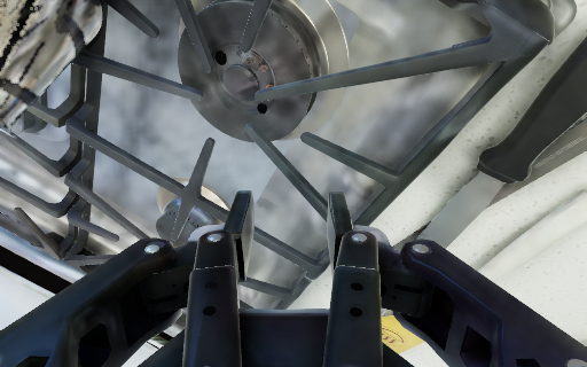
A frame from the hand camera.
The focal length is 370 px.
(1) What's the distance from my viewpoint to the surface at (200, 125)? I need it in mm.
Solution: 389 mm
(2) What's the 3D distance the black stove grate at pixel (54, 243) to the spatula at pixel (577, 210)? I need it in mm.
Solution: 574 mm
(3) distance from camera to the stove grates at pixel (518, 40)? I need it in mm.
Solution: 190 mm
(4) Measure the straight-line distance from the stove grates at pixel (518, 40) to the black handled utensil at pixel (519, 156). I need it in mm.
Solution: 91 mm
(5) Can you tell how far the black stove grate at pixel (54, 243) is from the camera? I need it in mm.
Solution: 494 mm
(6) Between the surface at (259, 188) and the black handled utensil at pixel (519, 156), which is nearer the lens?
Solution: the black handled utensil at pixel (519, 156)
(7) Given the spatula at pixel (577, 210) and the surface at (545, 257), return the one closer to the camera.
Solution: the spatula at pixel (577, 210)
